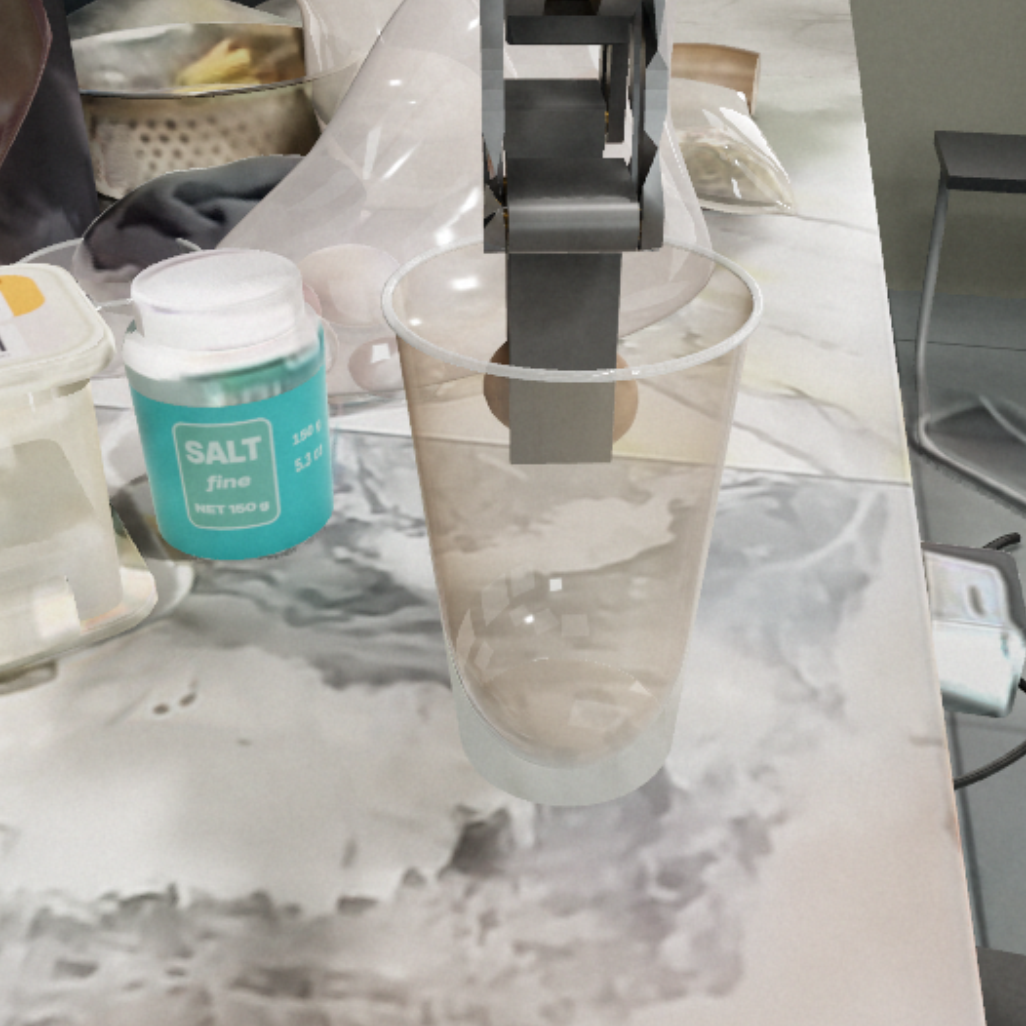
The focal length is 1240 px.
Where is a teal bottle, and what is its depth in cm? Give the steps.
Position in the image: (260, 482)
Endpoints: (140, 445), (329, 426)
Apparent span = sqrt((329 - 140)^2 + (445 - 426)^2) = 190 px
Actual span: about 6.0 cm
Depth = focal length * actual span / apparent span = 1240 * 6.0 / 190 = 39.2 cm
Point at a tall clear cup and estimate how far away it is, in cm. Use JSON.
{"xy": [543, 629], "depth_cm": 28.3}
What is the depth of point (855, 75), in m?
1.02
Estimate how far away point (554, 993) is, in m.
0.27
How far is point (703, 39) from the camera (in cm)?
113.7
